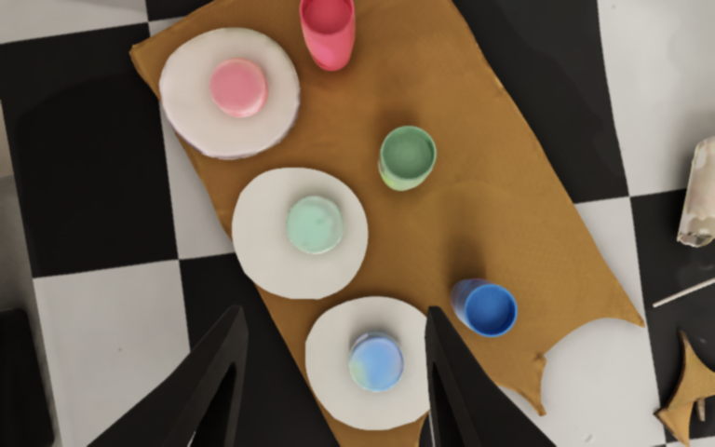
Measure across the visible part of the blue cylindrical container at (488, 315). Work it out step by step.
True span ≈ 2.3 cm
Opposite edges: (471, 328), (495, 283)
Span in pixels = √((495 - 471)² + (328 - 283)²) = 51 px
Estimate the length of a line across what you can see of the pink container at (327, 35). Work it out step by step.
True span ≈ 2.5 cm
Opposite edges: (303, 35), (354, 35)
Span in pixels = 354 - 303 = 51 px
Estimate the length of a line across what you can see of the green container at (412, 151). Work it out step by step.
True span ≈ 2.5 cm
Opposite edges: (381, 146), (430, 170)
Span in pixels = √((430 - 381)² + (170 - 146)²) = 55 px
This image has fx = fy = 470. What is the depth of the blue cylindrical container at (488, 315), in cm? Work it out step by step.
Distance from the camera = focal length · true span / span in pixels = 470 · 2.3 / 51 = 21.2 cm
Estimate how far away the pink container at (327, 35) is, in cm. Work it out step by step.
Distance from the camera = focal length · true span / span in pixels = 470 · 2.5 / 51 = 23.0 cm
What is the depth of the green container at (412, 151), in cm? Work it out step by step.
Distance from the camera = focal length · true span / span in pixels = 470 · 2.5 / 55 = 21.4 cm
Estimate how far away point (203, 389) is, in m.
0.102
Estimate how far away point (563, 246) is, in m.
0.255
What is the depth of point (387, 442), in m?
0.254
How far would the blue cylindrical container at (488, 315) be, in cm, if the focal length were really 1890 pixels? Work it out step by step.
Distance from the camera = focal length · true span / span in pixels = 1890 · 2.3 / 51 = 85.2 cm
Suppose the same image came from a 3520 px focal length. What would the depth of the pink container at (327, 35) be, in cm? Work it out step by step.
Distance from the camera = focal length · true span / span in pixels = 3520 · 2.5 / 51 = 172.5 cm
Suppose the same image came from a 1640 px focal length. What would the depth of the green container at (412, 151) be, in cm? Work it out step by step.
Distance from the camera = focal length · true span / span in pixels = 1640 · 2.5 / 55 = 74.5 cm
